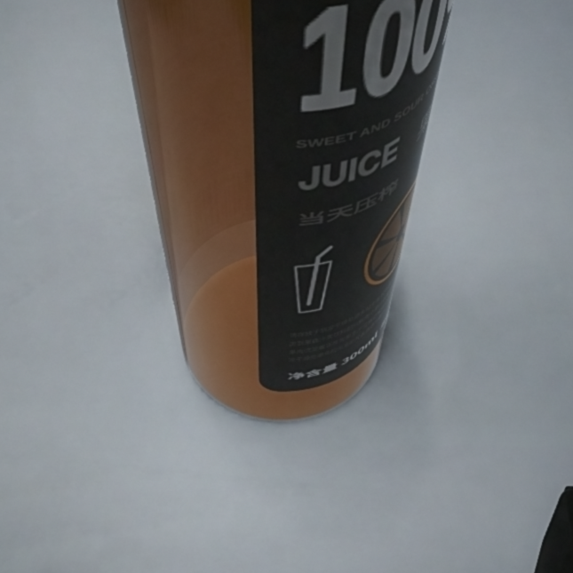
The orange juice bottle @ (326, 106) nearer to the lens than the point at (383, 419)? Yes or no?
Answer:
yes
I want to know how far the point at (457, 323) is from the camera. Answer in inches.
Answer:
~8.0 inches
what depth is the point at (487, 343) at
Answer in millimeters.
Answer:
~199 millimeters
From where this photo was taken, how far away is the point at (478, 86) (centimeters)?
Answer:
~26.2 centimeters
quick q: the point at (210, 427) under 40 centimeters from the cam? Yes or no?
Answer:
yes
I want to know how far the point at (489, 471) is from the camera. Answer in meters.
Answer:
~0.178 meters
